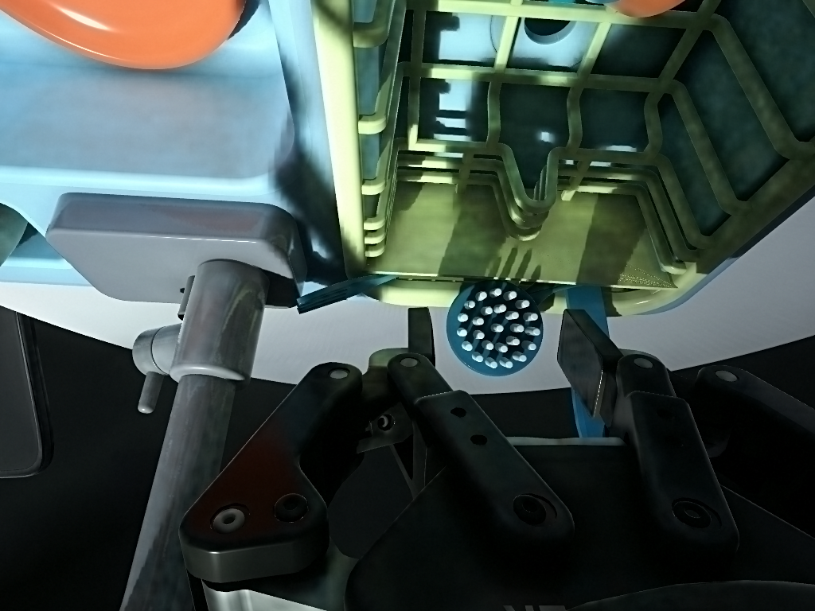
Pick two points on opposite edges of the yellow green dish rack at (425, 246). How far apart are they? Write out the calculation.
Real span ≈ 9.8 cm
Edge pixels: (562, 2), (562, 284)
Span in pixels = 284 - 2 = 282 px
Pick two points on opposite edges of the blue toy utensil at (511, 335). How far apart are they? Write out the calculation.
Real span ≈ 3.6 cm
Edge pixels: (509, 374), (515, 284)
Span in pixels = √((515 - 509)² + (374 - 284)²) = 90 px
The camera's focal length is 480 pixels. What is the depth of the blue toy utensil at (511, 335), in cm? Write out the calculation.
Depth = focal length · real span / span in pixels = 480 · 3.6 / 90 = 19.2 cm
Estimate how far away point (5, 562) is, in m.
1.049
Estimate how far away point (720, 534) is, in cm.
7.1
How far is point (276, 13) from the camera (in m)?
0.107
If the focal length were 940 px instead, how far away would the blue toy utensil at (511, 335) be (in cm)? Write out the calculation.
Depth = focal length · real span / span in pixels = 940 · 3.6 / 90 = 37.6 cm
